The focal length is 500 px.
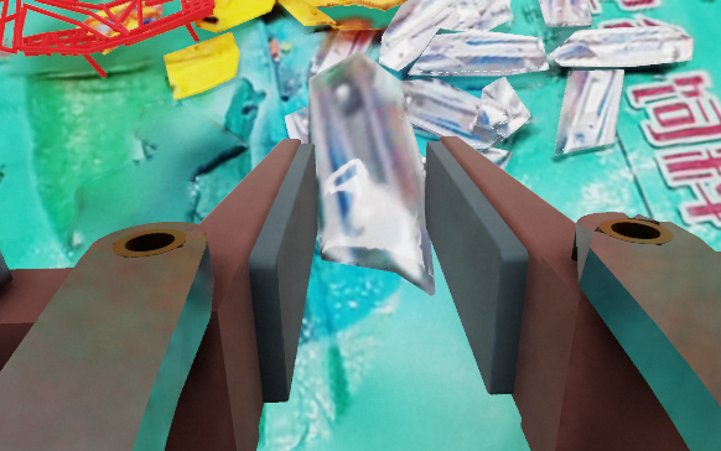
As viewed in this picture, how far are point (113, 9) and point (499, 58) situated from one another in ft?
0.724

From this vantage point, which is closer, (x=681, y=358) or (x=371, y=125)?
(x=681, y=358)

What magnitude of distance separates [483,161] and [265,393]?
53mm

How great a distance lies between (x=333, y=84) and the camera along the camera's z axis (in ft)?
0.402

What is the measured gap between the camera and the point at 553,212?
63 mm

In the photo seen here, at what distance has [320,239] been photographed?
11.1 cm

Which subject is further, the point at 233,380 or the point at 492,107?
the point at 492,107

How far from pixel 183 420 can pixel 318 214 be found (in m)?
0.071

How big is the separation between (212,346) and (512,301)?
0.107 ft

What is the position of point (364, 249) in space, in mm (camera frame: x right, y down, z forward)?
(1, 5, 110)

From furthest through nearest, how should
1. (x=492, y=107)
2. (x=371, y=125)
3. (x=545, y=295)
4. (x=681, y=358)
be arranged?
(x=492, y=107) > (x=371, y=125) > (x=545, y=295) > (x=681, y=358)

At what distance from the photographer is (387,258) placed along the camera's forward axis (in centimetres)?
11.0

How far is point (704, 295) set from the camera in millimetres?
33

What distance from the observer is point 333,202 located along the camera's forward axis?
0.113 metres

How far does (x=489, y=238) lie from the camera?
0.058 metres

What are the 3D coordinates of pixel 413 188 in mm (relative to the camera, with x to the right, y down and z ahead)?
(12, -8, 115)

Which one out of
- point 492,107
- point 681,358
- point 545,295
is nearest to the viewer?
point 681,358

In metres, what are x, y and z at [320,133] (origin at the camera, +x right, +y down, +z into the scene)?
(-0.010, -0.022, 0.119)

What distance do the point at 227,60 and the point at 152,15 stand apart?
62 mm

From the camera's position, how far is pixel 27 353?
29mm

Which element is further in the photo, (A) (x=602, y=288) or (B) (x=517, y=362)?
(B) (x=517, y=362)

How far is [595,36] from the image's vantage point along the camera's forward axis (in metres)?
0.233
